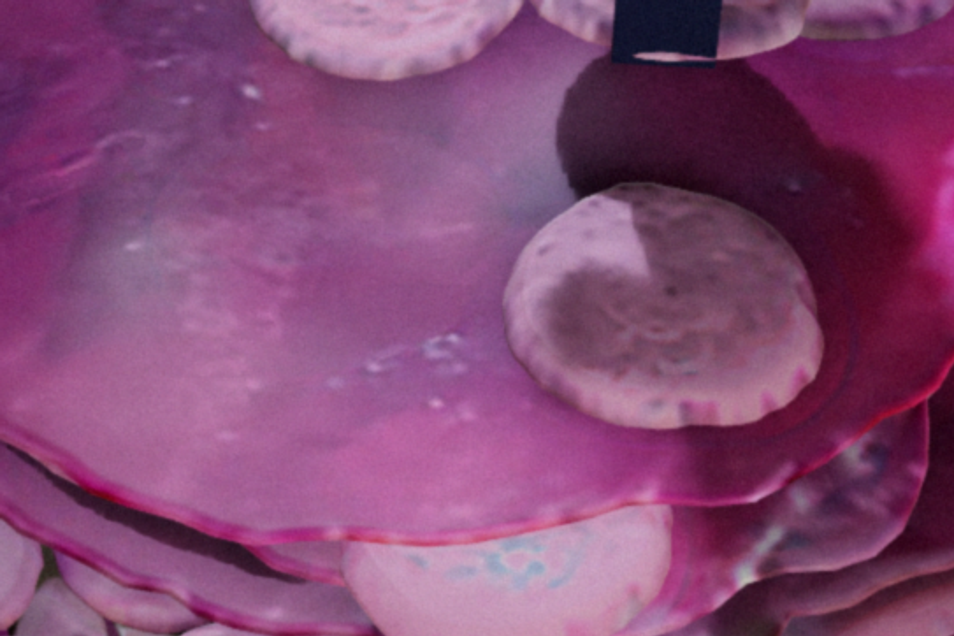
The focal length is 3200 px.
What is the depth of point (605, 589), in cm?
74.0
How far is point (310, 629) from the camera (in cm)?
75.1
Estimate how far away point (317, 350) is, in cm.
79.6
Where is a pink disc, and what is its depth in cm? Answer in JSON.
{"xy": [647, 285], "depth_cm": 80.5}
